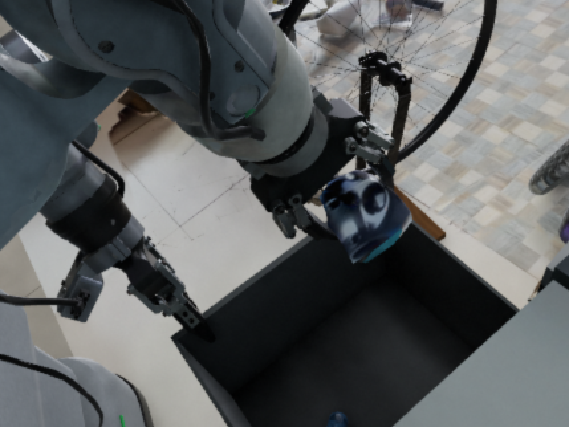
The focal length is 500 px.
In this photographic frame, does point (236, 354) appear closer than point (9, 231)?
No

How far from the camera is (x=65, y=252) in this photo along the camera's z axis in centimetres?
165.3

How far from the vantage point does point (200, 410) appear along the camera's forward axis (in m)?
1.24

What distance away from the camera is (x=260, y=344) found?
614mm

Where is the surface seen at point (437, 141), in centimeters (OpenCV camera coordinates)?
(47.9, -22.8, 158.2)

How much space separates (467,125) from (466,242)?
0.44m

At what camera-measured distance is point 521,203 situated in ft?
4.53

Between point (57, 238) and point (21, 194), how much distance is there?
1653mm

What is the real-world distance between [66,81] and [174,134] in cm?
172.3

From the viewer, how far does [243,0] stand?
0.22m

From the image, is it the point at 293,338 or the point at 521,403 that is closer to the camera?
the point at 521,403

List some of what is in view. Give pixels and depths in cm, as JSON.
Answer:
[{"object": "wheel truing stand", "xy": [397, 129], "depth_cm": 117.6}]

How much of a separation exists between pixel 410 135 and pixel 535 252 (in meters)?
0.54

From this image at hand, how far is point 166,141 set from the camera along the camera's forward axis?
1.88m

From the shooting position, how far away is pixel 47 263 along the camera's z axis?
164.4 cm

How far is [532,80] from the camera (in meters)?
1.65

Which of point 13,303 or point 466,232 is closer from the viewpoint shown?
point 13,303

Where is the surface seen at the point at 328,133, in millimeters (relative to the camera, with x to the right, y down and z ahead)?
(28, -52, 326)
